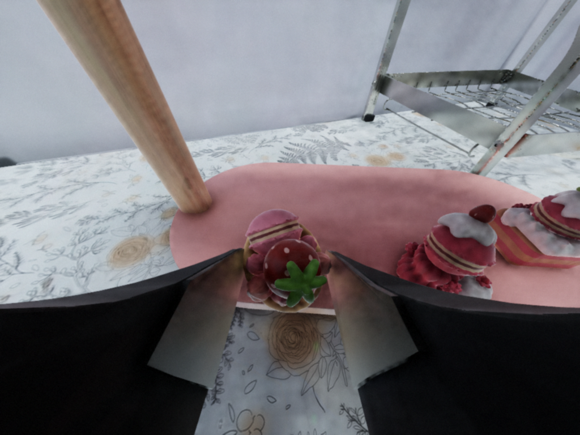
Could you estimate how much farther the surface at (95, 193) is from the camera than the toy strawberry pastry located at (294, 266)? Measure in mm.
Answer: by 172 mm
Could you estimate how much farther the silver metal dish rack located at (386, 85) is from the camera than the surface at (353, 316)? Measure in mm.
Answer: by 290 mm
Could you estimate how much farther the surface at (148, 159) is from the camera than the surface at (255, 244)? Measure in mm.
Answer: by 34 mm
